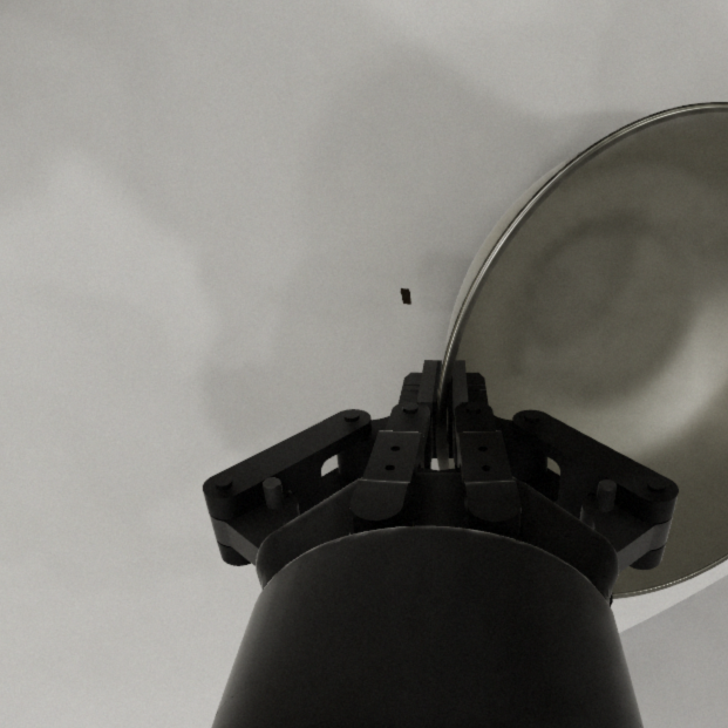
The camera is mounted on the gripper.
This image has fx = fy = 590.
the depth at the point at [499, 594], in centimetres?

8.3 cm.

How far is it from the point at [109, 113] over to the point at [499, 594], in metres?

0.253 m.

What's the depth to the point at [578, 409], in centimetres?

30.0 cm.

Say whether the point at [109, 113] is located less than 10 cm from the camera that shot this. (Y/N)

N.

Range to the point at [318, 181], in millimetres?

258 mm.

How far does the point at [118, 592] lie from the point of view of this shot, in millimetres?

344 mm.

